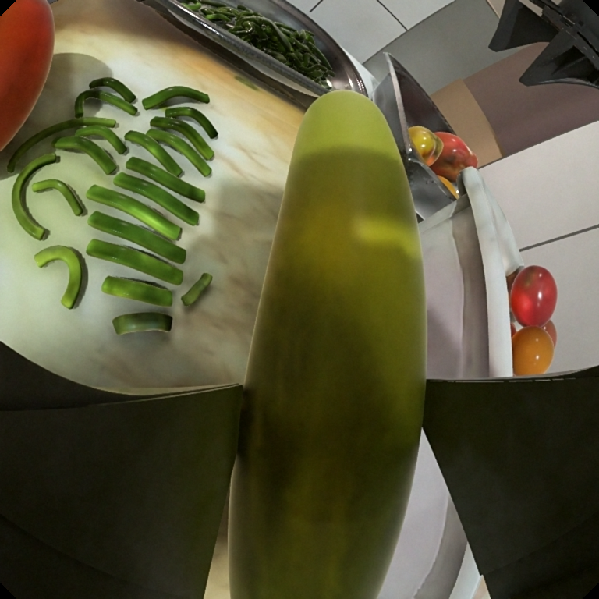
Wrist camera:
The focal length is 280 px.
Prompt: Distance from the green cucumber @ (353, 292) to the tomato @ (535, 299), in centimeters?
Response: roughly 30.9 cm

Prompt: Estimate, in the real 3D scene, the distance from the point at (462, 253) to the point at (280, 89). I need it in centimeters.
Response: roughly 20.3 cm

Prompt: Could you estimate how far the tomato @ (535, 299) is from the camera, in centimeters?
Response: roughly 24.9 cm

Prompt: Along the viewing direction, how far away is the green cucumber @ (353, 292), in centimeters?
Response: roughly 7.8 cm

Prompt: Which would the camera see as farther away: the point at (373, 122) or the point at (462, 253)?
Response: the point at (462, 253)

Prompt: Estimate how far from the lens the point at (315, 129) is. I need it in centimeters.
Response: roughly 12.0 cm

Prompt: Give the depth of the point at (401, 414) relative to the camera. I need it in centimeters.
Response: roughly 7.0 cm

